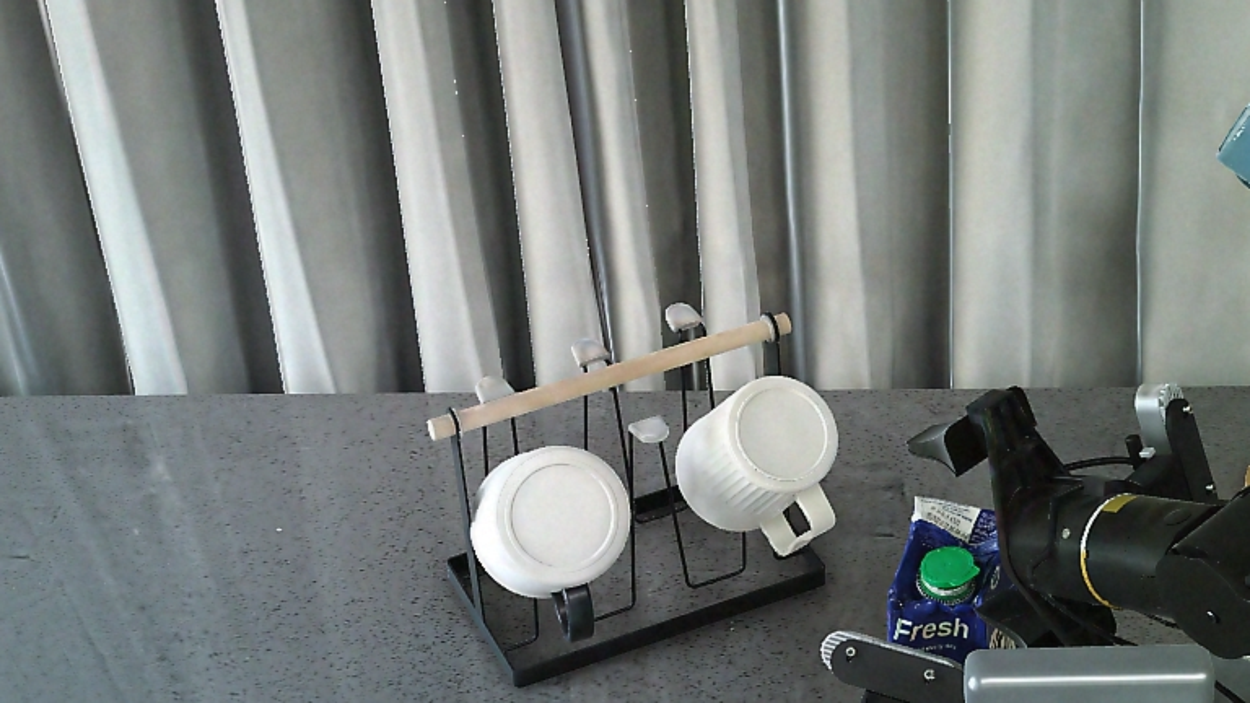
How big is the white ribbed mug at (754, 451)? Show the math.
Real size ≈ 10.2 cm
Edge pixels: (720, 405), (818, 535)
Apparent size = √((818 - 720)² + (535 - 405)²) = 163 px
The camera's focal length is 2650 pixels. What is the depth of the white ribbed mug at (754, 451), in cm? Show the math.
Distance from the camera = focal length × real size / apparent size = 2650 × 10.2 / 163 = 165.8 cm
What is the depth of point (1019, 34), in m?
1.75
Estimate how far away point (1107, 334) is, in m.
1.98
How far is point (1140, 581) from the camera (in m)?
1.26
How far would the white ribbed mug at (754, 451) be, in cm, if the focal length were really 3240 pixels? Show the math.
Distance from the camera = focal length × real size / apparent size = 3240 × 10.2 / 163 = 202.7 cm
